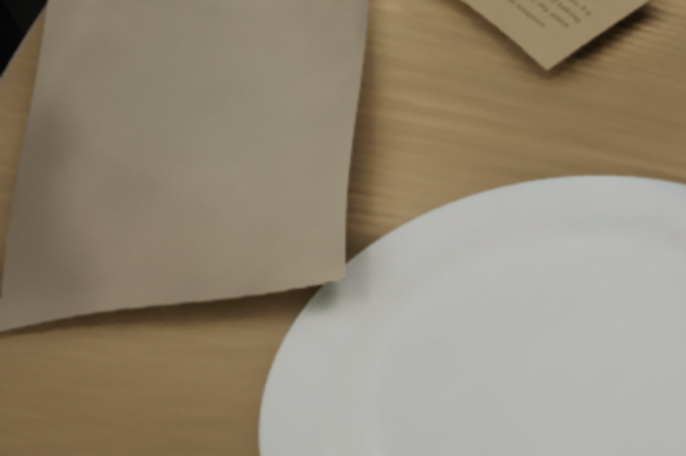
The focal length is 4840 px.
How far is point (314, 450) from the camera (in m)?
1.45
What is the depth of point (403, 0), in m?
1.59
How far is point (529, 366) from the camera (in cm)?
146.1
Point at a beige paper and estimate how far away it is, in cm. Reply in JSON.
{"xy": [175, 74], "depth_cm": 157.2}
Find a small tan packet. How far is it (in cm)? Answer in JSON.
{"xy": [547, 15], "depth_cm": 157.5}
